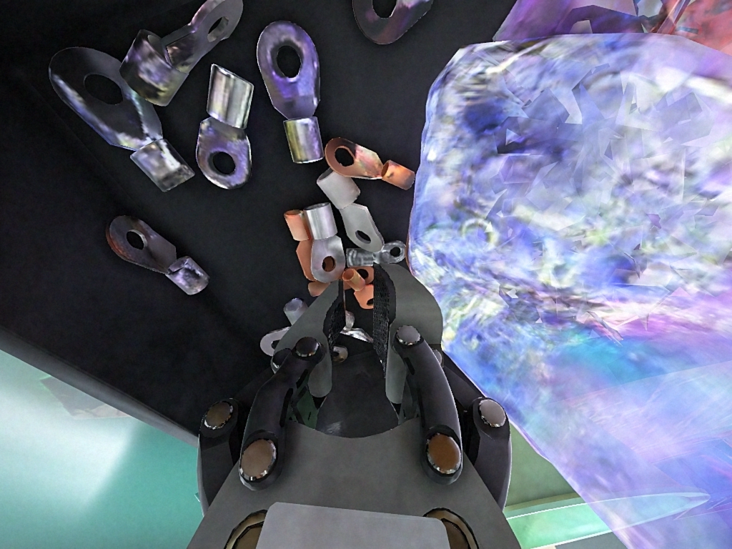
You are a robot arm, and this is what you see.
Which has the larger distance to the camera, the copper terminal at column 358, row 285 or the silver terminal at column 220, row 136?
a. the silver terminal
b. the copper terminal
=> b
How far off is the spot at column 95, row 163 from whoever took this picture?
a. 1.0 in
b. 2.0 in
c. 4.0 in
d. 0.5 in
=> c
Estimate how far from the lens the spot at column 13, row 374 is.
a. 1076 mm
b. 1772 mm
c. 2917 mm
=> a
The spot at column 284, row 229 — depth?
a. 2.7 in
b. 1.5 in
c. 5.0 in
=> c
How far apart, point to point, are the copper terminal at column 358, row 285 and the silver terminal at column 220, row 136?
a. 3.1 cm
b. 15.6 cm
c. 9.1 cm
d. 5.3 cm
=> c
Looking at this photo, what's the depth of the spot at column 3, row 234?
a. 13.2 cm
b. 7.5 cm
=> b
